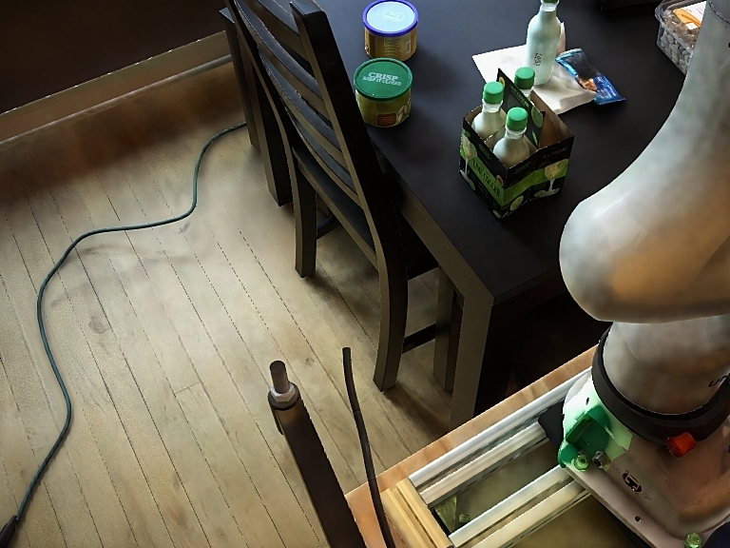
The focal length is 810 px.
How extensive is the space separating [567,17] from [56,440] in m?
1.338

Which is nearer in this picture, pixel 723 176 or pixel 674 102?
pixel 723 176

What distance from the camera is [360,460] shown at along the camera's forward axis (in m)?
1.715

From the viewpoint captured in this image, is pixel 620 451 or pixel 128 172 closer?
pixel 620 451

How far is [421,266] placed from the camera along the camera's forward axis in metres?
1.508

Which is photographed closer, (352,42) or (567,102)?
(567,102)

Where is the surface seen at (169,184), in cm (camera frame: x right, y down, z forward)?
(-52.3, -24.1, 218.4)

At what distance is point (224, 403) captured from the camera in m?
1.804

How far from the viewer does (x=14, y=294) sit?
199.7cm

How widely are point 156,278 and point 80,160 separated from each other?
486 mm

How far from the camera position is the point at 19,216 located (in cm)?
214.0

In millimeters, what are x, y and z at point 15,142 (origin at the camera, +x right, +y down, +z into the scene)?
(-980, -369, 2287)

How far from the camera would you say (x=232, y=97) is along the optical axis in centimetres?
236.7

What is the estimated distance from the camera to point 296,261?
1.976 meters

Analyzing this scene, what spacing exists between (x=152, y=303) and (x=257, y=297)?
0.253 m

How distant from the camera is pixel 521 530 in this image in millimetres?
860

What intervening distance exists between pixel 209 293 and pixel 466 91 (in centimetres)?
94.0

